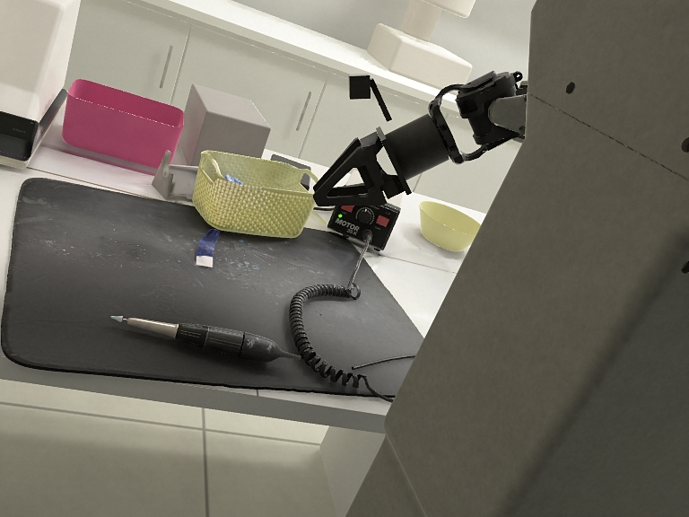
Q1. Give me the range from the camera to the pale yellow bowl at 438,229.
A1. Estimated at 1203mm.

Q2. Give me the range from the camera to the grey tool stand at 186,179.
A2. Estimated at 996mm.

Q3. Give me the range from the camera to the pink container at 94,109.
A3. Estimated at 979mm.

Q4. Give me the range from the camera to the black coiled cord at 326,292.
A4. Estimated at 859mm.

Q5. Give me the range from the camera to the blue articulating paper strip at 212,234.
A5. Estimated at 895mm.

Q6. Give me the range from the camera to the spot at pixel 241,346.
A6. Estimated at 660mm.

